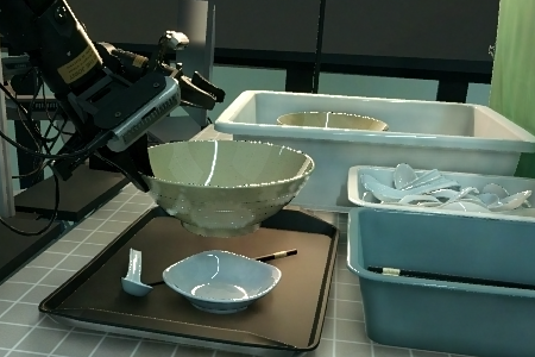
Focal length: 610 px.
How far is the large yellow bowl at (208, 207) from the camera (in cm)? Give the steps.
True size ≈ 16.9 cm
Edges: (150, 188), (301, 188)
Apparent size = 301 - 150 = 151 px
Distance = focal length × true size / apparent size = 610 × 16.9 / 151 = 68.3 cm
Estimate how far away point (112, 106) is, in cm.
55.1
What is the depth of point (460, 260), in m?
0.782
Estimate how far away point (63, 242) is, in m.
0.880
